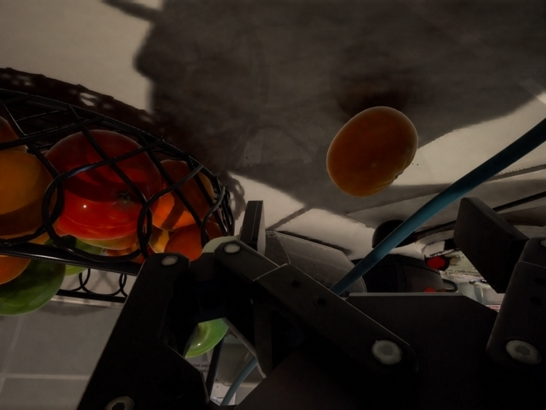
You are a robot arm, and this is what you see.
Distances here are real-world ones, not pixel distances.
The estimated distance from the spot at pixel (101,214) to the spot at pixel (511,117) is 241mm.
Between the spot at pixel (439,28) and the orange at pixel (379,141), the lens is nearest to the spot at pixel (439,28).
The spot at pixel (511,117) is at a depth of 211mm.
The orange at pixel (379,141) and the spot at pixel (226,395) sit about 359mm from each other.
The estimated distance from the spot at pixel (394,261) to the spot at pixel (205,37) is 431mm.
